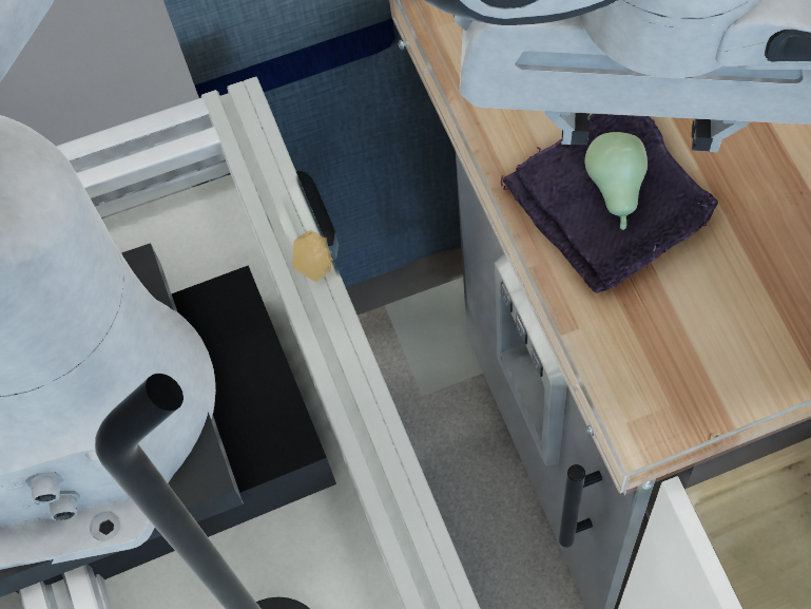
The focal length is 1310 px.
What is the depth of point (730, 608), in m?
0.82
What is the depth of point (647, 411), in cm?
79.1
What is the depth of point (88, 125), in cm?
147.2
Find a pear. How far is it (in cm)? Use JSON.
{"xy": [621, 160], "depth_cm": 80.4}
